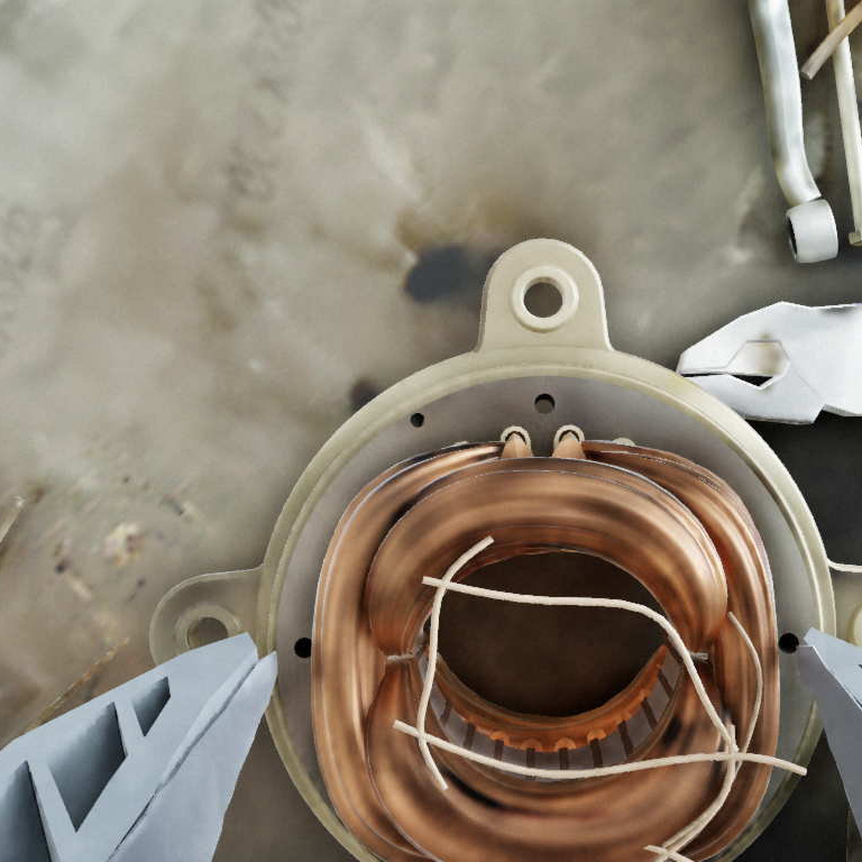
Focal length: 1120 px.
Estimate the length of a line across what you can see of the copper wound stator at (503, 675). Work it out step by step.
Actual size ≈ 9.7 cm
Opposite edges: (340, 843), (748, 425)
Size in pixels = √((748 − 340)² + (843 − 425)²) = 584 px
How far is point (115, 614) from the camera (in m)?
0.232
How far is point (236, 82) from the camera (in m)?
0.235
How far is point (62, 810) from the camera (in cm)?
12.1
